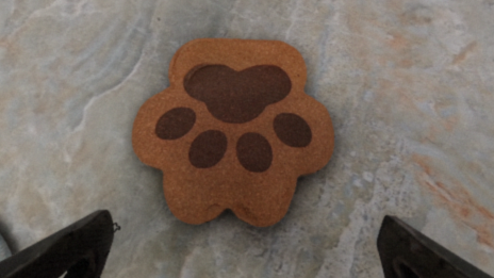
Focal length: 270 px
**open gripper how much for the brown paw shaped coaster at 250,118?**
119 mm.

**Can you tell how far the brown paw shaped coaster at 250,118 is from the camera?**
162 mm.

